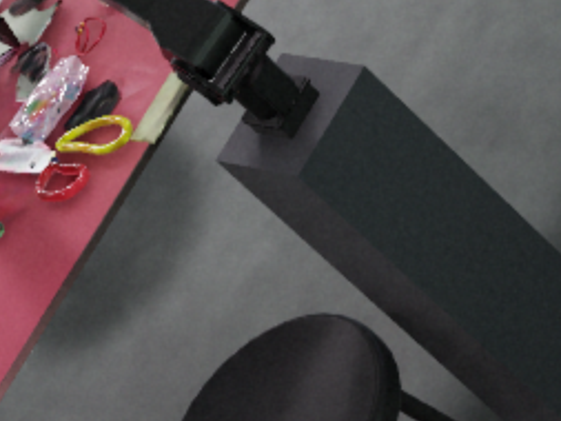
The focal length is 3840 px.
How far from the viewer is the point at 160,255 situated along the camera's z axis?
17.434ft

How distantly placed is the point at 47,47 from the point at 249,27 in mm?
468

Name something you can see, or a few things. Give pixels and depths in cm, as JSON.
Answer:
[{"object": "iridescent bag", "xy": [32, 116], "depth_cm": 431.6}]

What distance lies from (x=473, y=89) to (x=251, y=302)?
0.409 meters

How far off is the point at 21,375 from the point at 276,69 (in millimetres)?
1485

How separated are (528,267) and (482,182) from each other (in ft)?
0.394

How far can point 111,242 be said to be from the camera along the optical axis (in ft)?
17.740

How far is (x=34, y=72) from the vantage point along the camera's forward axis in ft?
14.323

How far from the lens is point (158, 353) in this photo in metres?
5.187

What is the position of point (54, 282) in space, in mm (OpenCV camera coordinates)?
(-243, 77, 4121)

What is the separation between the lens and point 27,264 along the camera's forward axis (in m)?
4.173

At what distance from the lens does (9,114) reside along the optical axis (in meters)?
4.371

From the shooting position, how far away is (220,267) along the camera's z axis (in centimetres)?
521.1

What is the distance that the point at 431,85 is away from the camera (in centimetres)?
514.6

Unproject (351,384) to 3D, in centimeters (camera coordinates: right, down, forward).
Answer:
(7.7, 18.8, 415.0)
